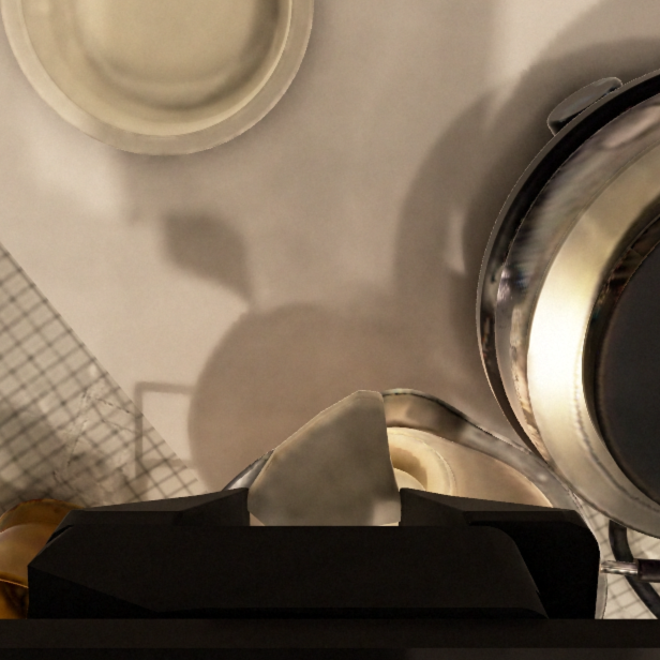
measured depth of the spot at pixel (227,647) ... 4 inches
the spot at pixel (196,430) camera depth ... 11 inches
distance between the spot at pixel (250,659) and the spot at pixel (572,326) ... 5 inches
closer to viewer the off-white wedge at pixel (321,480) vs the spot at pixel (250,659) ... The spot at pixel (250,659)
Distance (the spot at pixel (260,328), the off-white wedge at pixel (321,480)) ... 4 inches
est. distance the spot at pixel (227,647) to the spot at pixel (616,541) ... 9 inches
the spot at pixel (572,326) z-depth ... 8 inches
distance between the spot at pixel (196,430) and the spot at pixel (73,459) ... 2 inches
